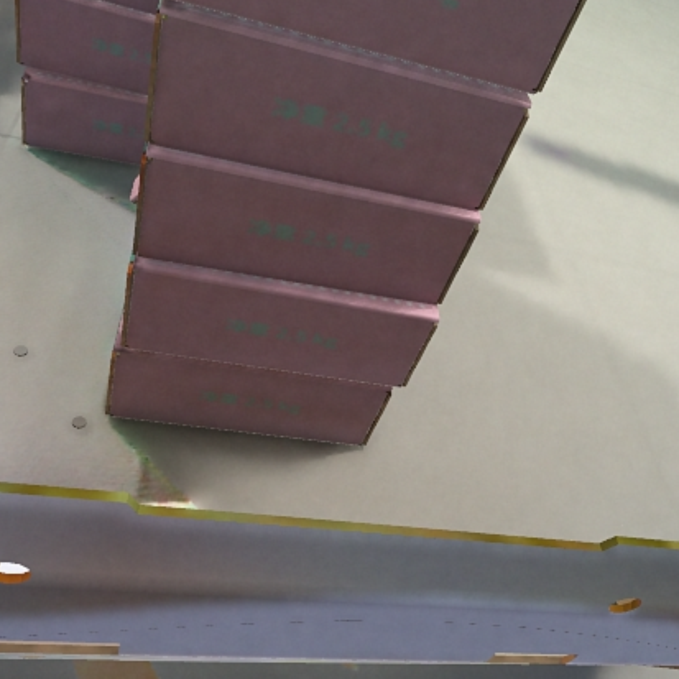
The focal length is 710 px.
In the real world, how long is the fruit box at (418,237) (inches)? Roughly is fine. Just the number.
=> 10
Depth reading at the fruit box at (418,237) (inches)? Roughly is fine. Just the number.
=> 22
